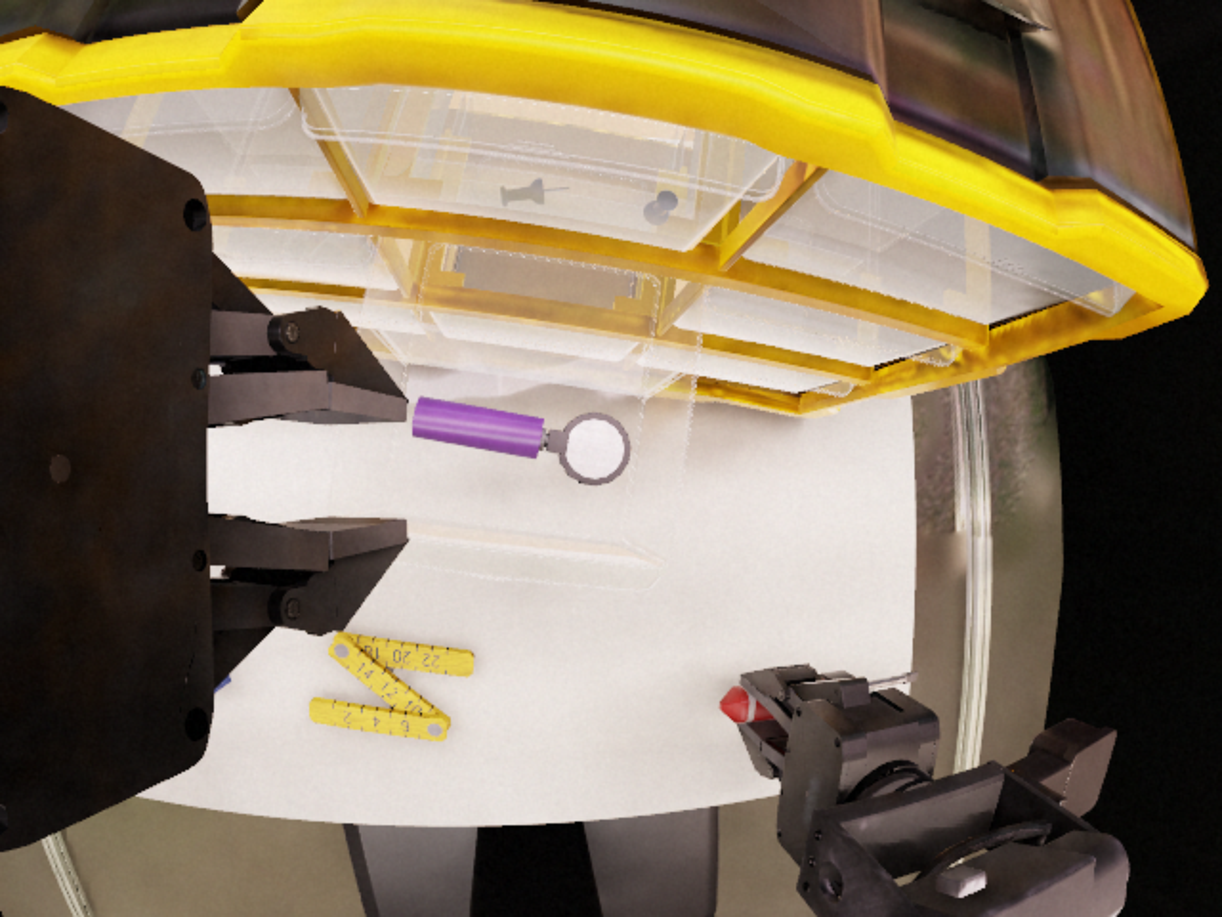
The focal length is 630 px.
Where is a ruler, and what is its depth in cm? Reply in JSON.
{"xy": [358, 660], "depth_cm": 37.1}
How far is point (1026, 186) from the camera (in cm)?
11.8
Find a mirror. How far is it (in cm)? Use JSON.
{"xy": [581, 446], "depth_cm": 27.3}
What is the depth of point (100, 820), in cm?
85.0
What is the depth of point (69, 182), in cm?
4.5
